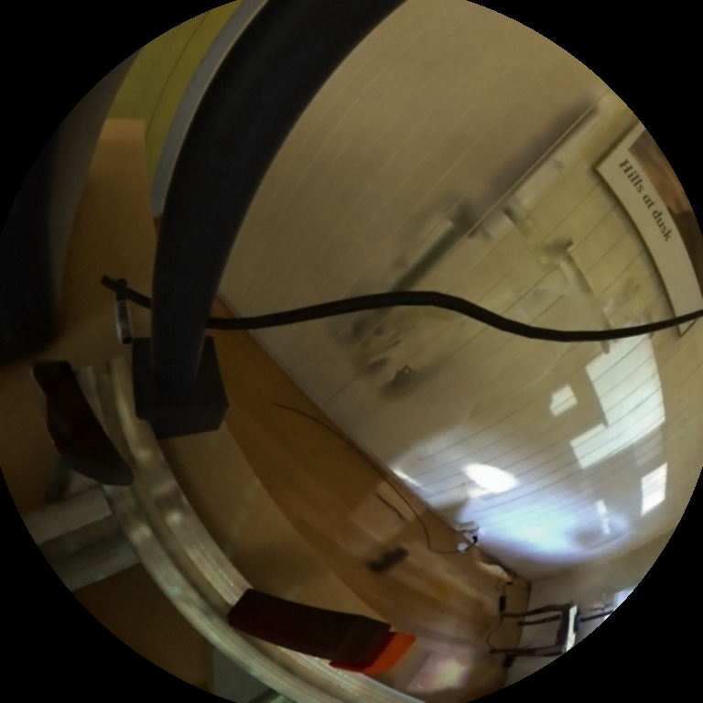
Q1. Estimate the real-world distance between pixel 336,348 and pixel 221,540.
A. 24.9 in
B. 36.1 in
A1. B

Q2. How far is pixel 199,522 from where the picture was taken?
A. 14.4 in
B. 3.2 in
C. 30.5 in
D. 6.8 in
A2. B

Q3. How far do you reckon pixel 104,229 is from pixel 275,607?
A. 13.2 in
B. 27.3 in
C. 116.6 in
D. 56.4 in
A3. A

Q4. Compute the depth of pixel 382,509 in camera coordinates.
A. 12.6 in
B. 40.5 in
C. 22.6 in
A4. B

